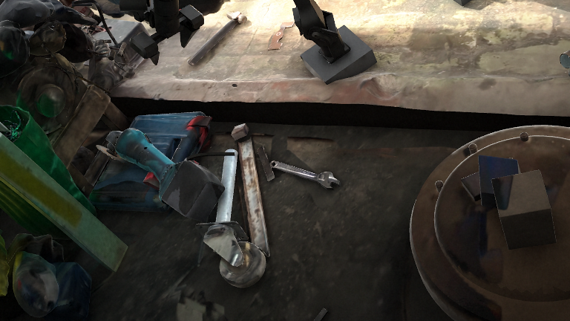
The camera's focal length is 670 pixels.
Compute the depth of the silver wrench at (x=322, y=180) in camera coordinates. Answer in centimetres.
about 156 cm

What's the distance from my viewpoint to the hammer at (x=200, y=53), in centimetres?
about 195 cm

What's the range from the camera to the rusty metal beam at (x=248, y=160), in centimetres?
about 171 cm

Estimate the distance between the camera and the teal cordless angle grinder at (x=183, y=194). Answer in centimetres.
about 156 cm

